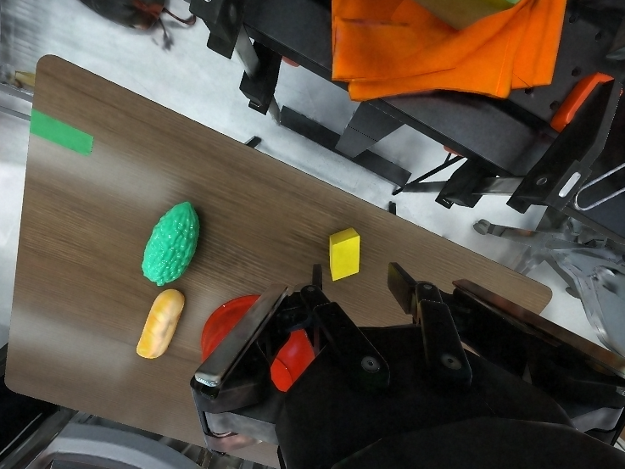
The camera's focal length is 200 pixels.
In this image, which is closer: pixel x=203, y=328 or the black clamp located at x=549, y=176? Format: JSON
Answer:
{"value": "black clamp located at x=549, y=176"}
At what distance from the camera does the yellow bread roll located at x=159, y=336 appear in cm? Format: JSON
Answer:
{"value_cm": 24.7}
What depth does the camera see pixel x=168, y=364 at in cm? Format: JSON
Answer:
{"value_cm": 28.6}
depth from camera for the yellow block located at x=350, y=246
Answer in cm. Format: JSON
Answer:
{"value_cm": 19.7}
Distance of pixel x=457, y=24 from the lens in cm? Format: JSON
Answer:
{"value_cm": 12.3}
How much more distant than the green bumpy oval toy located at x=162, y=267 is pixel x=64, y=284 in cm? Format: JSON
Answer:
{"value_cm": 5.5}
